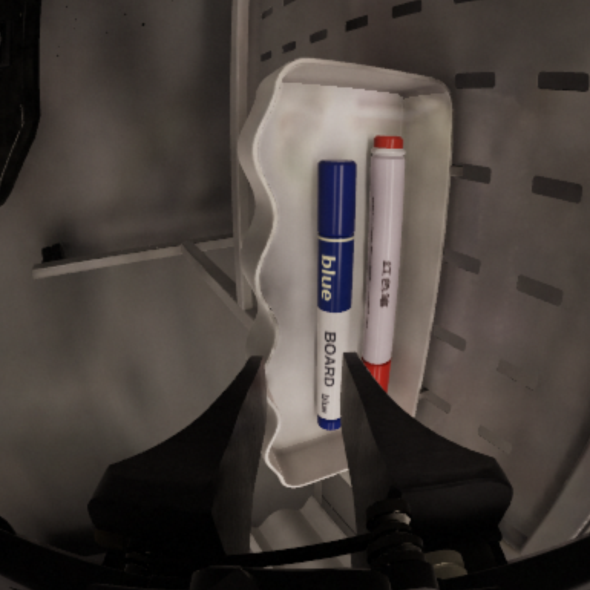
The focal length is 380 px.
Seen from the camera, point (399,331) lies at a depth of 201mm.
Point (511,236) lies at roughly 134mm from the camera.
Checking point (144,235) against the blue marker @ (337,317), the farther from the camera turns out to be point (144,235).
